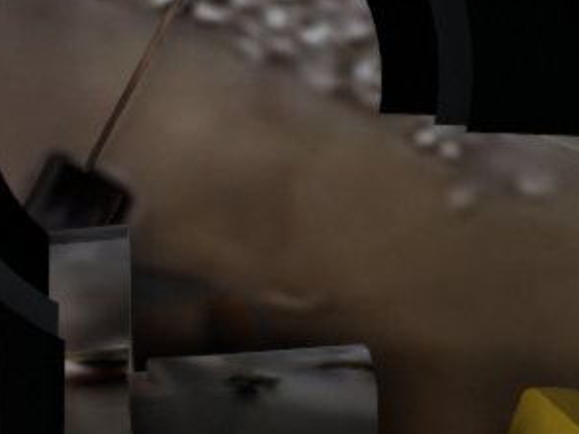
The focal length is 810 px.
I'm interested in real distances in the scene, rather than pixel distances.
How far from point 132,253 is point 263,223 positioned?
19 mm

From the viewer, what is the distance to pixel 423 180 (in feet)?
0.393

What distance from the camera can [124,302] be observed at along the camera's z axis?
10.3cm

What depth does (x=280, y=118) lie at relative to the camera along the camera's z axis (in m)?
0.117

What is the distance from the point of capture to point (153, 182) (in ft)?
0.377

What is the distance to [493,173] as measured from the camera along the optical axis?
0.397 ft

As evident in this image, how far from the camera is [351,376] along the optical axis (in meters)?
0.108

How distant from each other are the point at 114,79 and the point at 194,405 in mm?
47

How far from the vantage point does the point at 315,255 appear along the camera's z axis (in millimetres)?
118

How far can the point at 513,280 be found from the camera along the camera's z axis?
12.2 centimetres

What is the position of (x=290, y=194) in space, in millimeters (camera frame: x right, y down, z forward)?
(0, -3, 117)

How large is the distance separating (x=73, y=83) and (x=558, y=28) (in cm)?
10.2

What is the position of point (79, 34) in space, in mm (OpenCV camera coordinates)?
(-30, -26, 112)

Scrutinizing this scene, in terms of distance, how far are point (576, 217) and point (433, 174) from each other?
0.022 m

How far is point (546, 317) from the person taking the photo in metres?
0.123

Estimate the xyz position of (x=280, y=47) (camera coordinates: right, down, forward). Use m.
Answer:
(-0.002, -0.024, 0.117)
